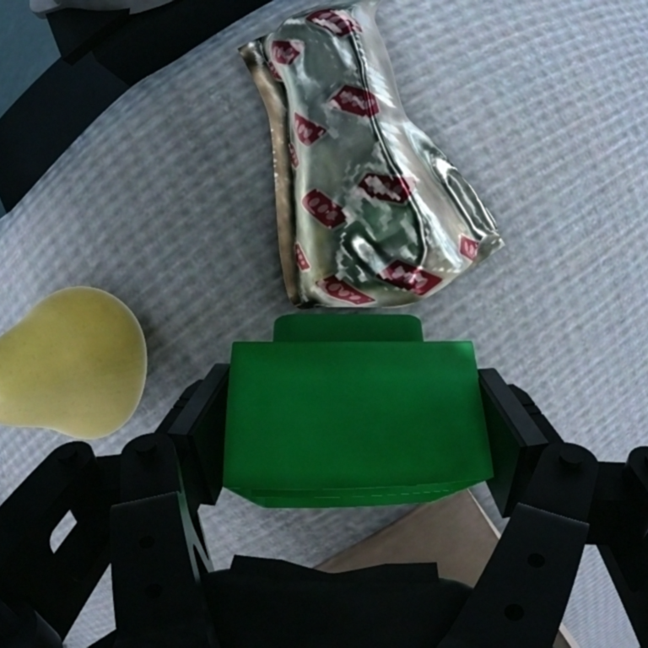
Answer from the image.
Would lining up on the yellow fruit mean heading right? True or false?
False.

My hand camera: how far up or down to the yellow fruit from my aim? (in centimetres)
0.4 centimeters up.

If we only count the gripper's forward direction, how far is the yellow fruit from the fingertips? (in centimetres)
1.9 centimeters.

